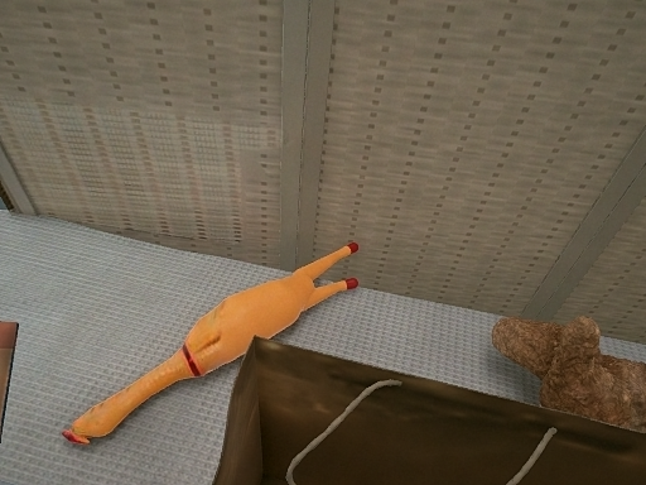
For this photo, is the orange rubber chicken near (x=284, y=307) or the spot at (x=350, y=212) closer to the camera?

the orange rubber chicken near (x=284, y=307)

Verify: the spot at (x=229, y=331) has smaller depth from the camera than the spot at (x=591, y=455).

no

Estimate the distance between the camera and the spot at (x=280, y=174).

0.628 m

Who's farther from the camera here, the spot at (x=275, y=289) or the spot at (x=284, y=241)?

the spot at (x=284, y=241)

